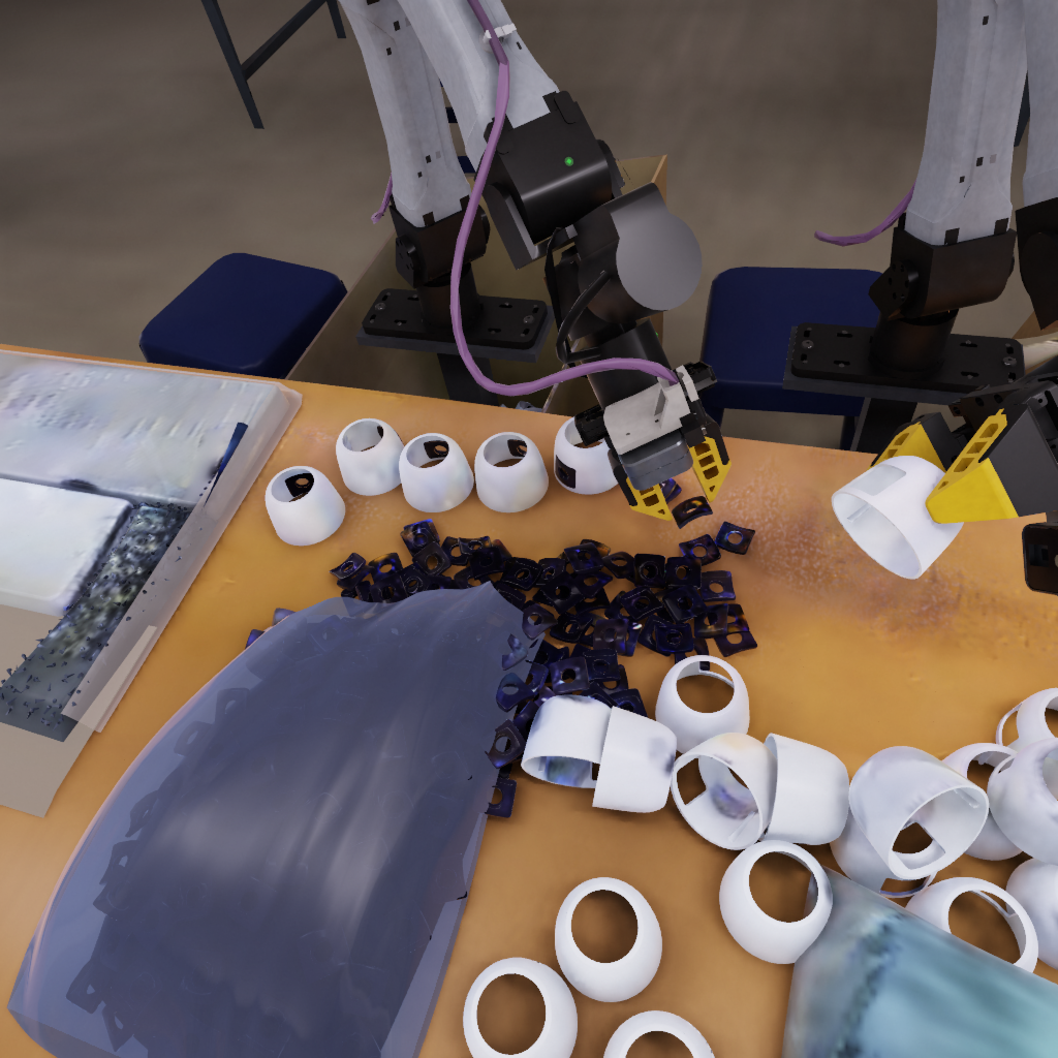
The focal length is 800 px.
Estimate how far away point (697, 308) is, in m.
1.964
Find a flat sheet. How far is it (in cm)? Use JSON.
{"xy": [28, 784], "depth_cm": 61.5}
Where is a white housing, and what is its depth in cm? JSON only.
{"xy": [361, 478], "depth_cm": 74.1}
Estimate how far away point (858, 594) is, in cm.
62.8
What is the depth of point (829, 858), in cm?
51.6
